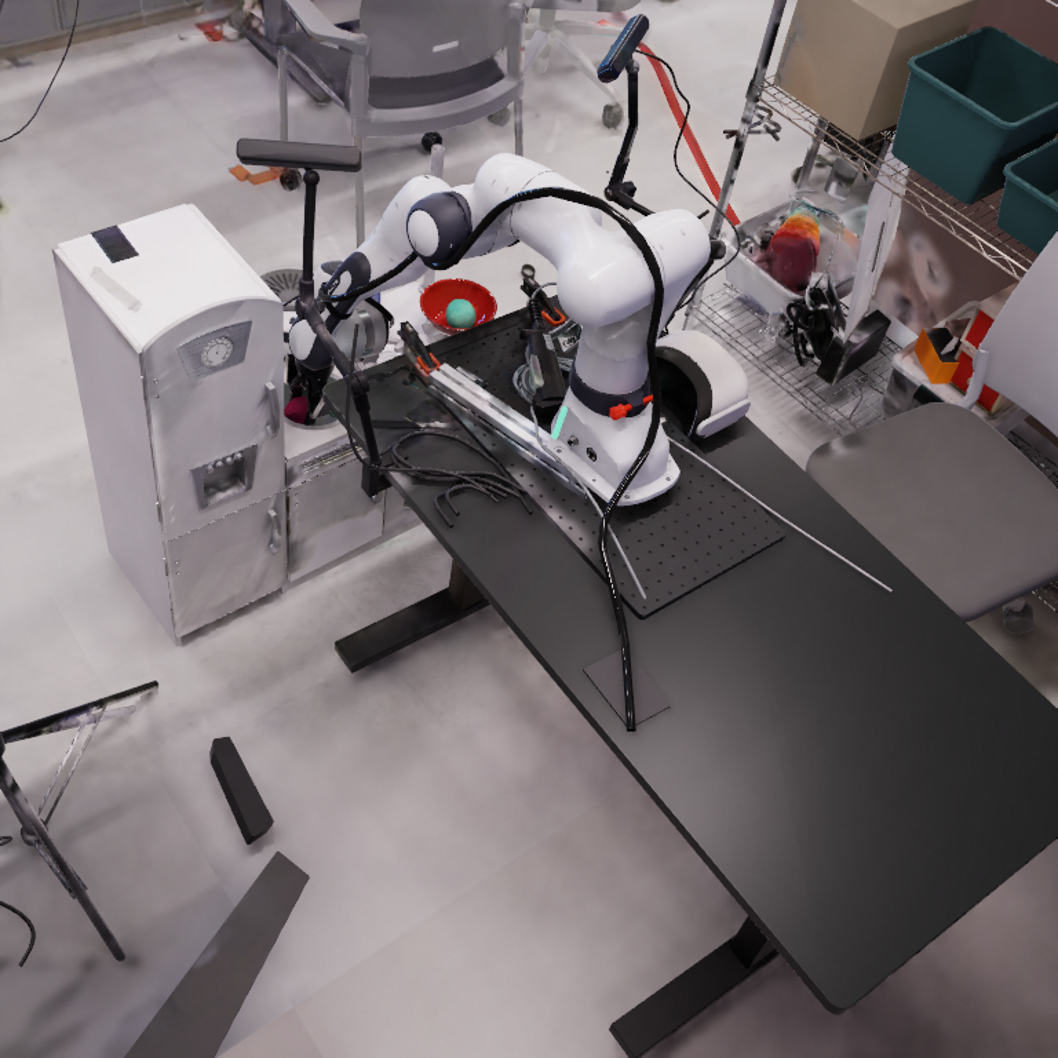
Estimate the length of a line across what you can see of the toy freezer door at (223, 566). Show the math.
Real size ≈ 25.4 cm
Edge pixels: (169, 589), (286, 540)
Apparent size = √((286 − 169)² + (589 − 540)²) = 127 px
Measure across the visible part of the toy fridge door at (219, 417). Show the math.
Real size ≈ 23.6 cm
Edge pixels: (150, 425), (283, 410)
Apparent size = √((283 − 150)² + (425 − 410)²) = 134 px
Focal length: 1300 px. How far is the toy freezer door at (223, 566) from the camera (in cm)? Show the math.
Distance from the camera = focal length × real size ÷ apparent size = 1300 × 25.4 ÷ 127 = 260.0 cm
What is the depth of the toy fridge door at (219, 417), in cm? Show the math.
Distance from the camera = focal length × real size ÷ apparent size = 1300 × 23.6 ÷ 134 = 229.0 cm
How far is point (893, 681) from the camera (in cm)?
189.9
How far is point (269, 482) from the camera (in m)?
2.444
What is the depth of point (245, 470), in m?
2.369
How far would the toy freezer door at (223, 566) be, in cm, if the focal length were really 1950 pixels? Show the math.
Distance from the camera = focal length × real size ÷ apparent size = 1950 × 25.4 ÷ 127 = 390.0 cm
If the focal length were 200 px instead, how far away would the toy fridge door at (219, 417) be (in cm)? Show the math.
Distance from the camera = focal length × real size ÷ apparent size = 200 × 23.6 ÷ 134 = 35.2 cm
